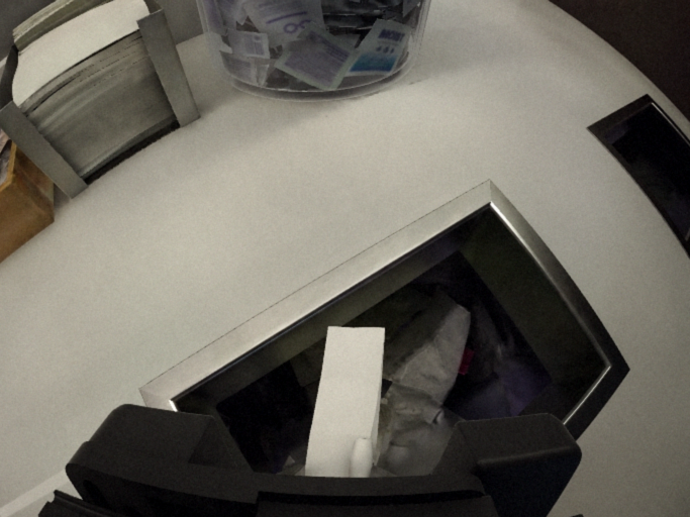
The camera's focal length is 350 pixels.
Gripper-view vertical move to the metal napkin holder near [154, 33]	Up
lateral gap from the jaws to the napkin near [66, 39]	Left: 21.4 cm
depth at the metal napkin holder near [154, 33]	16.6 cm
up-down alignment to the napkin near [66, 39], tool frame	Up: 26.0 cm
fingers to the napkin near [66, 39] forward along the approach axis	10.9 cm
